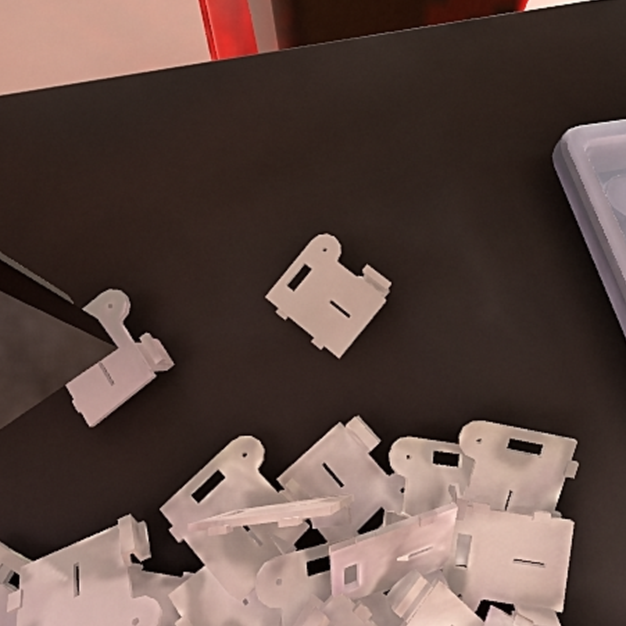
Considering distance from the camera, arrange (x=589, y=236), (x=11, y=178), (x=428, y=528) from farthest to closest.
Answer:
(x=11, y=178), (x=589, y=236), (x=428, y=528)

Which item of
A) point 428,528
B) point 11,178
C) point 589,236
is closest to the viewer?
point 428,528

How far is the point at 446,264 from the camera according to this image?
86 mm

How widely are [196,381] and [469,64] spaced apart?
0.340 ft

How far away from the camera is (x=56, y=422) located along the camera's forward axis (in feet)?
0.263

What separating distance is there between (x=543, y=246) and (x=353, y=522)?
71 millimetres

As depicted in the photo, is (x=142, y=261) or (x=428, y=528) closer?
(x=428, y=528)

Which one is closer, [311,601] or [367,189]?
[311,601]

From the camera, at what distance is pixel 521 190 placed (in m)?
0.092

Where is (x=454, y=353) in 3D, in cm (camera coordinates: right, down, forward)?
(2.9, 0.8, 7.9)

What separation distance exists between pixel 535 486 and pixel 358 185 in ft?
0.236

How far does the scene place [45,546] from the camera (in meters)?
0.072

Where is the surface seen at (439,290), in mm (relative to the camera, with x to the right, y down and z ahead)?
(27, -5, 84)

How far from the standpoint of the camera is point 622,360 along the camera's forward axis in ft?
0.247

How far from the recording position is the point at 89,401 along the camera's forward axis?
0.079m

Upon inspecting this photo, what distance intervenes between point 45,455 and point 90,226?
0.047 metres

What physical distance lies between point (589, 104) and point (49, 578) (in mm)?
150

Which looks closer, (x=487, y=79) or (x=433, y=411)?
(x=433, y=411)

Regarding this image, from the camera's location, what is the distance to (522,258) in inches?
3.37

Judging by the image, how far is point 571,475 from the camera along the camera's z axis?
5.9 centimetres

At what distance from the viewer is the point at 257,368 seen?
0.081 meters

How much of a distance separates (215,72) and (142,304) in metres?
0.063

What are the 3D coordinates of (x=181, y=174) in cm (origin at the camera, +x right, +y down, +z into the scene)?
(-2.9, -3.1, 9.9)
